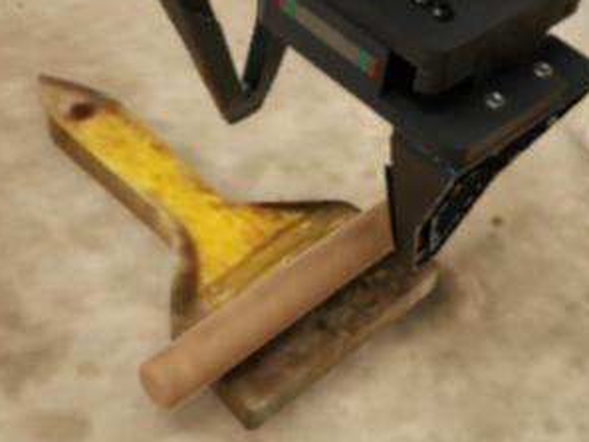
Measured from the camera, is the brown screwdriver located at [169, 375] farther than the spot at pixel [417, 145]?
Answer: yes
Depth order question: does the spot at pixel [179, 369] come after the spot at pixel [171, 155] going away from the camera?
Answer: no
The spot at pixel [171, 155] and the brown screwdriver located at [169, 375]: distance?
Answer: 4.8 inches
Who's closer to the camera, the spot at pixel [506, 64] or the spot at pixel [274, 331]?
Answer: the spot at pixel [506, 64]
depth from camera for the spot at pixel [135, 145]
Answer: 17.7 inches
